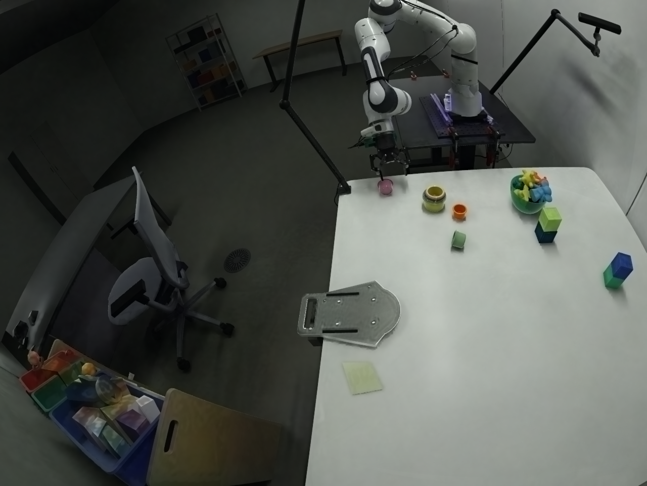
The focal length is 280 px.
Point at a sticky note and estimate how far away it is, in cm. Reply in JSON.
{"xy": [358, 382], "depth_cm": 63.0}
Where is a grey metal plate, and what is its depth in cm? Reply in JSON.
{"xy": [379, 309], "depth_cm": 73.0}
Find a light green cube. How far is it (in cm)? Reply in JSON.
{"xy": [552, 220], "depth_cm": 64.6}
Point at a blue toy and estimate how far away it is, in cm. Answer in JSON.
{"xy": [542, 191], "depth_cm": 71.5}
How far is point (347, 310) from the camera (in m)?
0.754
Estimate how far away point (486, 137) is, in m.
0.964
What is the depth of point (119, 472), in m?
0.362
